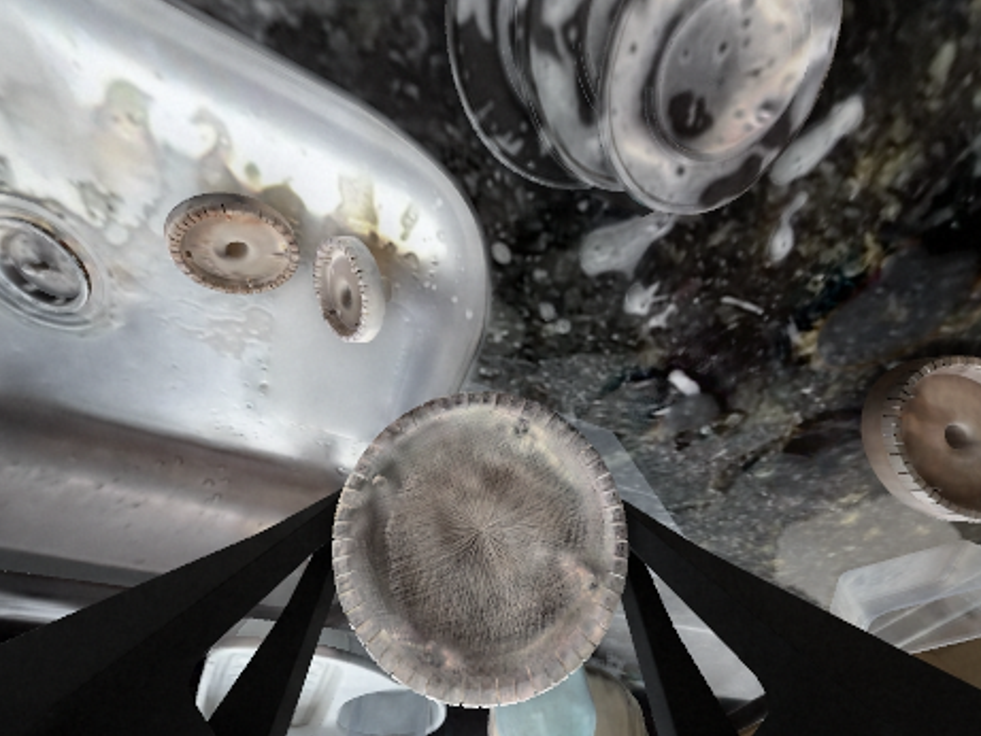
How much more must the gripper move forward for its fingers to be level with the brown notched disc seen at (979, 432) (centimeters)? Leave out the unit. 6.3
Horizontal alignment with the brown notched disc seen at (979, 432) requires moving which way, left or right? right
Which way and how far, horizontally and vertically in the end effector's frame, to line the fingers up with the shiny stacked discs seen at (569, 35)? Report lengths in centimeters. 2.5 right / 13.3 up
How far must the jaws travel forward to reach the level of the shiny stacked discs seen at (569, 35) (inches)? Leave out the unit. 1.9
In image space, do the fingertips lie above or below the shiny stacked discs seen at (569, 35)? below
